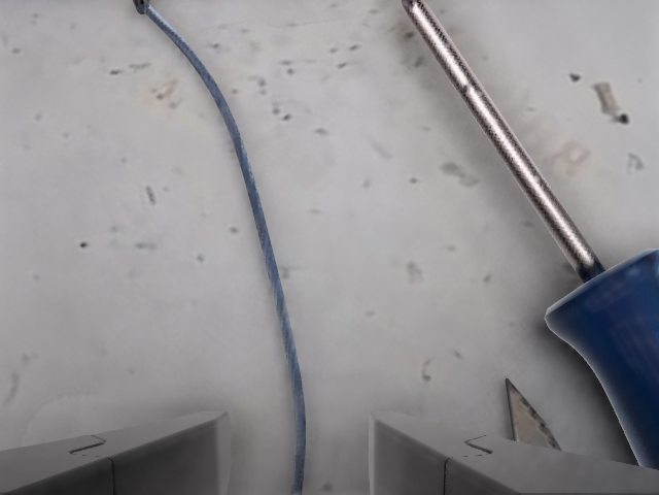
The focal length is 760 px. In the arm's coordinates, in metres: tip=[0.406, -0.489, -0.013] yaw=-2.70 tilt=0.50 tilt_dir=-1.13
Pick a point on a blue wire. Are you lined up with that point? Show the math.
Blue wire: pixel (261, 225)
Where the gripper would land: (301, 434)
Gap right in the picture ≈ -0.008 m
Gap up in the picture ≈ 0.039 m
Picture right, in the arm's axes = (cos(yaw), sin(yaw)) = (cos(-2.70), sin(-2.70)) = (-0.904, -0.427)
Picture up, in the arm's axes = (-sin(yaw), cos(yaw)) = (0.427, -0.904)
Move = gap right · picture right + gap up · picture up = -0.008 · (-0.904, -0.427) + 0.039 · (0.427, -0.904) = (0.024, -0.032) m
Target = tip + move = (0.406, -0.489) + (0.024, -0.032) = (0.430, -0.521) m
Distance to move = √(0.024² + (-0.032)²) = 0.040 m
Lined up (within 0.02 m)? 0.040 ≥ 0.02, so no
